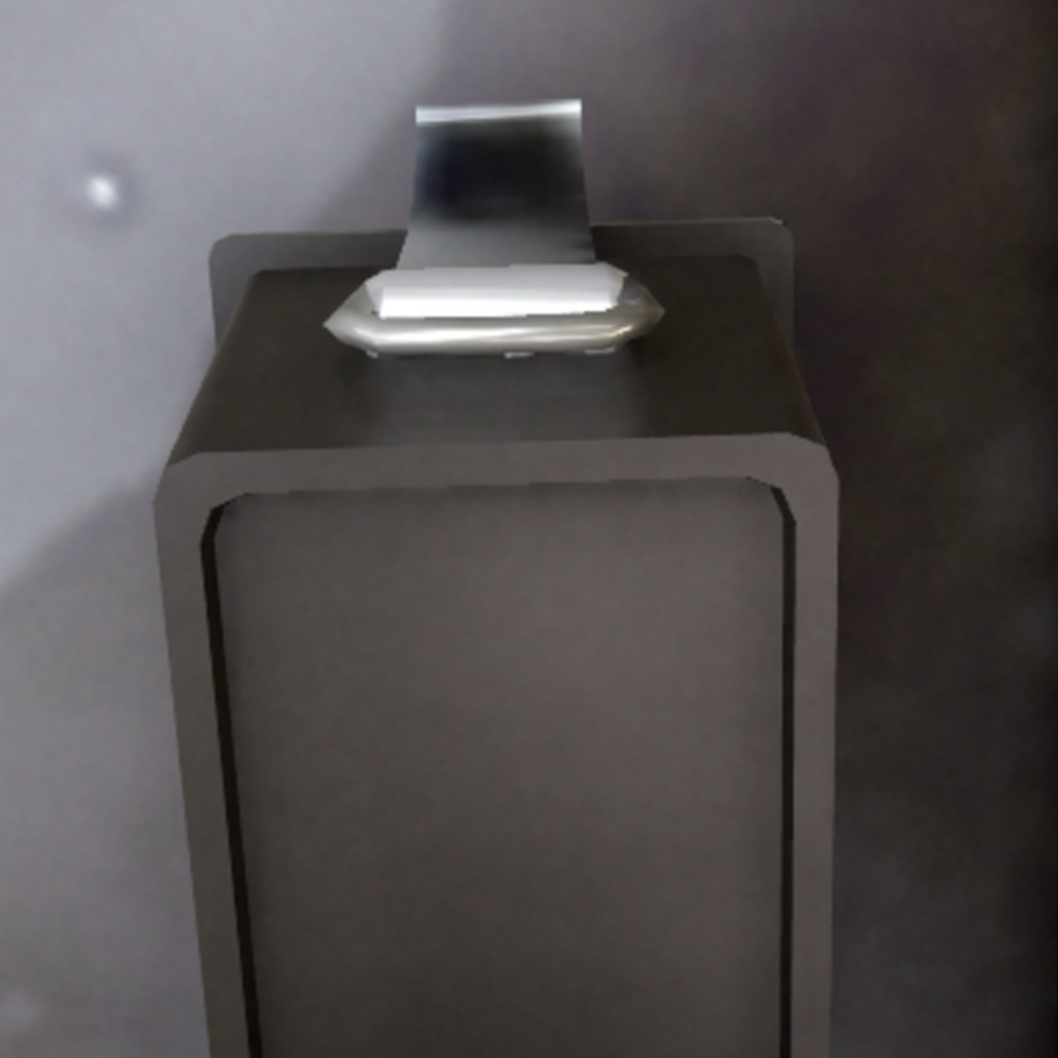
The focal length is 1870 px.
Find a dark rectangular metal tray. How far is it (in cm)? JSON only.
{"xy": [615, 668], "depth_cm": 7.8}
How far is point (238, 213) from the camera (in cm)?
14.2
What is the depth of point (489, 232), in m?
0.095
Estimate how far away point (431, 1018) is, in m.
0.083
